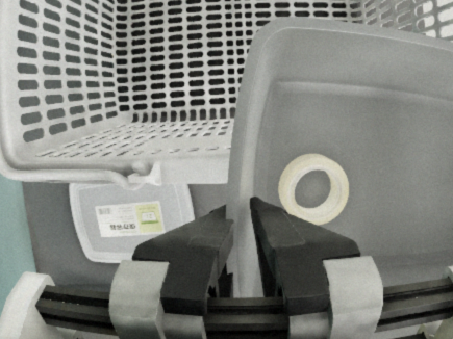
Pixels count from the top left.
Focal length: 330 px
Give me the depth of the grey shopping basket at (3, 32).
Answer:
9.1 in
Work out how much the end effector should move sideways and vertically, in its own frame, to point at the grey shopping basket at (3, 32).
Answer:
left 8.8 in and up 3.9 in
